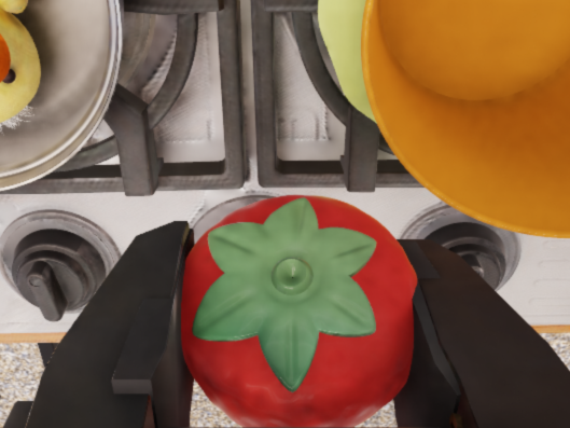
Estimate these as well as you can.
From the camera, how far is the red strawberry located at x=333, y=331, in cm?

It's about 8.1 cm away.

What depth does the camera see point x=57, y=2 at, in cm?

16.4 cm from the camera.

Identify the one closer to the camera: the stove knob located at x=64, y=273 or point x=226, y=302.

Looks like point x=226, y=302.

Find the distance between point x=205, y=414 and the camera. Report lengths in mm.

That's 1064 mm.

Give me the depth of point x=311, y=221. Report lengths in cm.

9.1 cm from the camera.

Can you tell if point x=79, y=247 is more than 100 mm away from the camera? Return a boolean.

True

